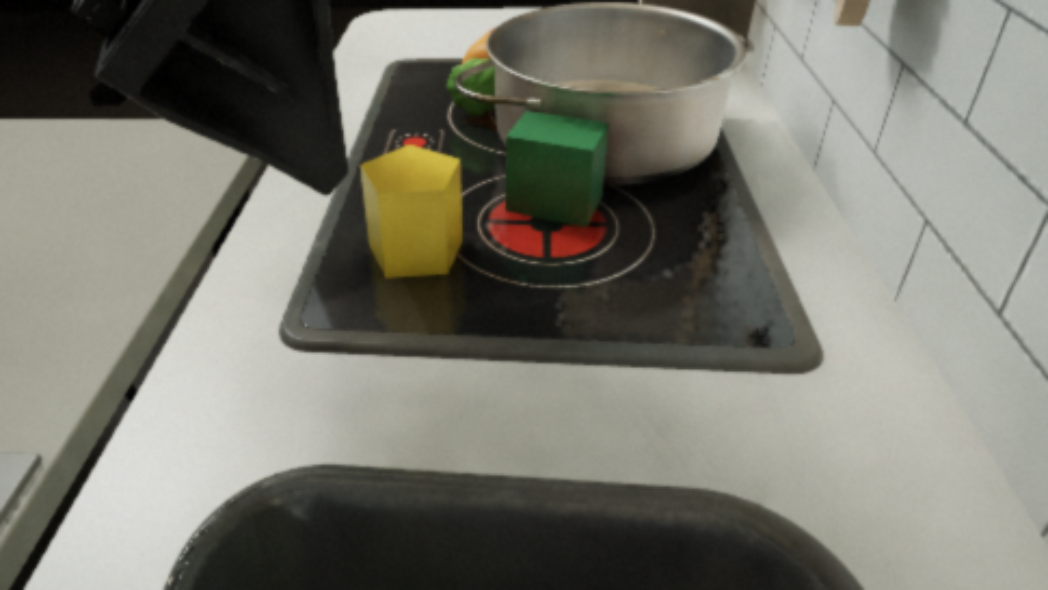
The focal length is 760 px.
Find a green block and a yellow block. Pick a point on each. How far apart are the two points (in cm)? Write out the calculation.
Green block: pixel (558, 154), depth ≈ 31.5 cm
Yellow block: pixel (400, 215), depth ≈ 28.8 cm
Difference in the image plane ≈ 7.0 cm
Depth difference = 31.5 - 28.8 = 2.7 cm
Straight-line distance = √(difference in the image plane² + depth difference²) = √(7.0² + 2.7²) = 7.5 cm
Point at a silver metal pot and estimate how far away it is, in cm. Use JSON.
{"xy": [632, 78], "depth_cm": 42.8}
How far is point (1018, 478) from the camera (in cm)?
21.3
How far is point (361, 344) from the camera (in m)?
0.274
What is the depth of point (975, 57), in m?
0.238
